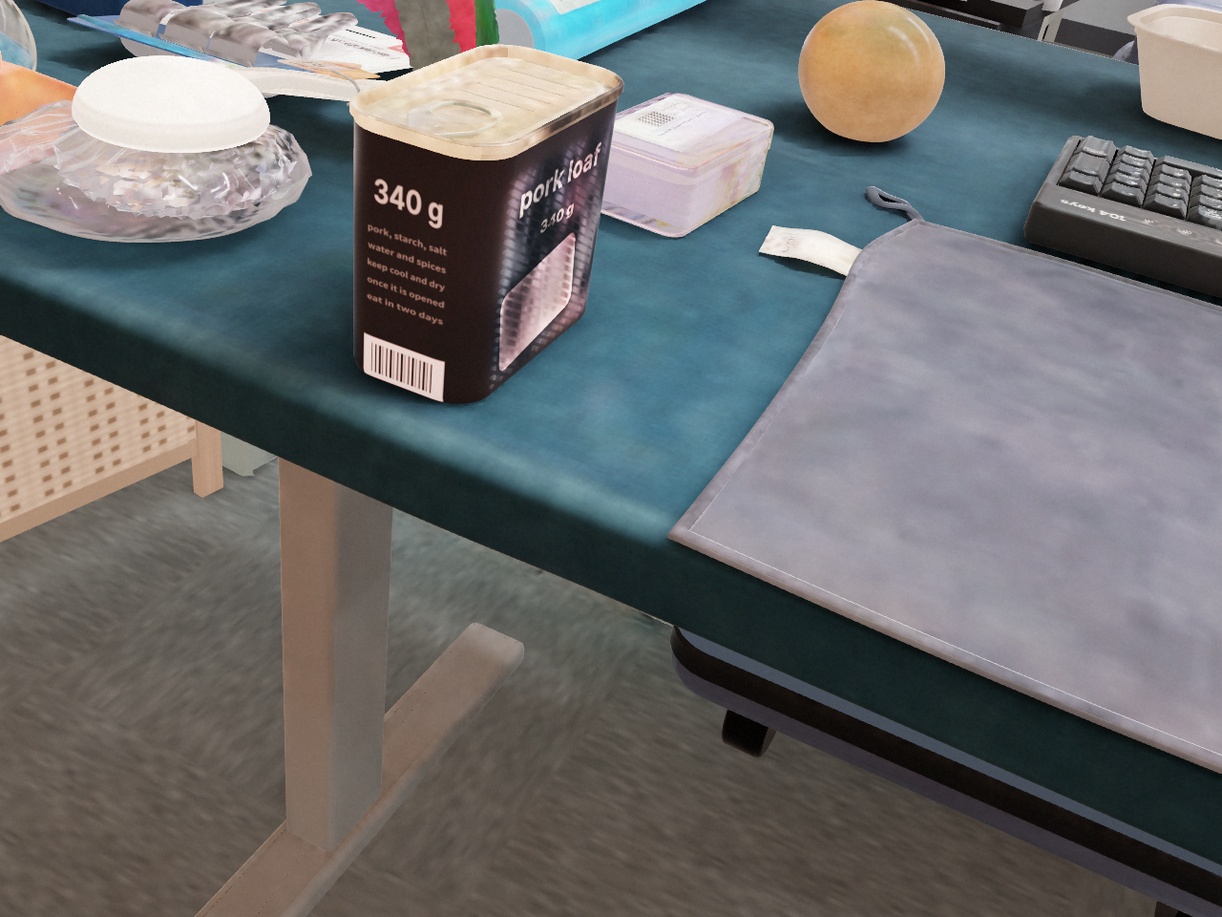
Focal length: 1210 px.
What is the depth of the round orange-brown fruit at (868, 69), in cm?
60.9
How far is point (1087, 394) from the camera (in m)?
0.42
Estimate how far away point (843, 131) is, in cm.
62.1
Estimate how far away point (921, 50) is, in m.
0.59
